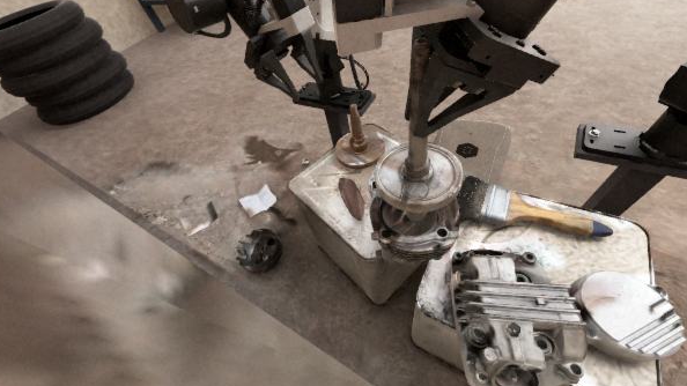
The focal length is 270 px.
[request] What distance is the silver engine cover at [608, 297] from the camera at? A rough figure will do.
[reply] around 12 inches
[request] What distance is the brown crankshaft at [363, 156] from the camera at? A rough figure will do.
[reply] around 21 inches
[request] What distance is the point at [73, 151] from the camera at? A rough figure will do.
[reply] around 49 inches
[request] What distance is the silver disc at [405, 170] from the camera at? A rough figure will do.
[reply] around 12 inches
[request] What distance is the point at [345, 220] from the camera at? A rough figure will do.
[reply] around 18 inches
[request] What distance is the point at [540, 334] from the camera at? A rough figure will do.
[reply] around 11 inches
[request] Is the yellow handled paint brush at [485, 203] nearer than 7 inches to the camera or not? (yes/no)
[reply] no
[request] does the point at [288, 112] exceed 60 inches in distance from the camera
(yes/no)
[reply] no
